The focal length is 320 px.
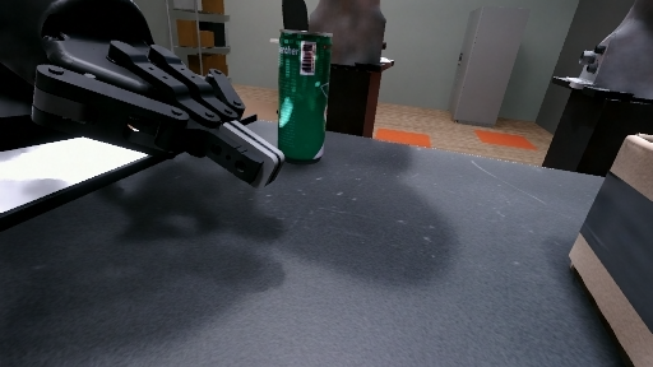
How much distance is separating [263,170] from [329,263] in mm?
74

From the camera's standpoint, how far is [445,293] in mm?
187

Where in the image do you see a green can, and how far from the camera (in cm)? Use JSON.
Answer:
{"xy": [309, 112], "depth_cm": 32.0}

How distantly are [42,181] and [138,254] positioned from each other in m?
0.16

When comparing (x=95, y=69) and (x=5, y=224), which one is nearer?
(x=95, y=69)

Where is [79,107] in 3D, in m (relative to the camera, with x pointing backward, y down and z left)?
(-0.139, -0.033, 0.107)

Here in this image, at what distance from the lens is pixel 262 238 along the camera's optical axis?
22.1 cm

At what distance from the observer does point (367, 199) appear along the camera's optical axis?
0.942 feet

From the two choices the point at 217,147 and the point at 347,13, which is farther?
the point at 347,13

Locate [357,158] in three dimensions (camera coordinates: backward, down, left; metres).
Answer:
(-0.380, -0.030, -0.037)

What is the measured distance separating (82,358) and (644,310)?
246 millimetres

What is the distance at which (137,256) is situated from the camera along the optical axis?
194mm

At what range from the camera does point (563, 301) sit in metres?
0.19

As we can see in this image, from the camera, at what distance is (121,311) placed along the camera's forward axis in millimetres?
158

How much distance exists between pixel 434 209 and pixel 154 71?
0.23 meters

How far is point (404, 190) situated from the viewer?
1.018ft

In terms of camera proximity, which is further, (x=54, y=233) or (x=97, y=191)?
(x=97, y=191)

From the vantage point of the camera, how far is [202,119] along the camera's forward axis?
0.550 feet
